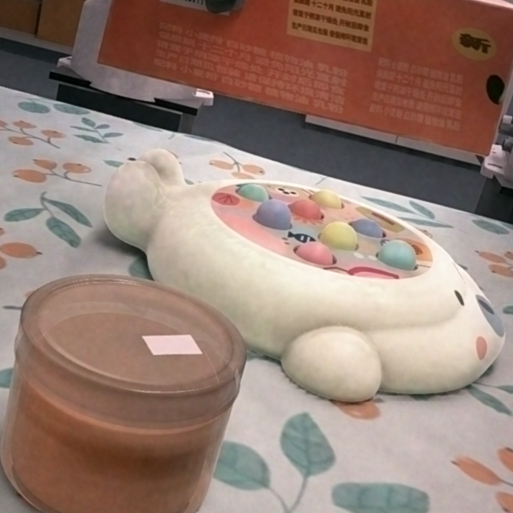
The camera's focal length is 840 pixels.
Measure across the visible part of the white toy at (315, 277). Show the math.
Real span ~ 24.3 cm
Opposite edges: (142, 155), (468, 384)
Span in the image = sqrt((468 - 142)**2 + (384 - 155)**2) = 398 px
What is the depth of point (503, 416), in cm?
43.8
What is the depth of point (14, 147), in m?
0.68
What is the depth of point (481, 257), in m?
0.67
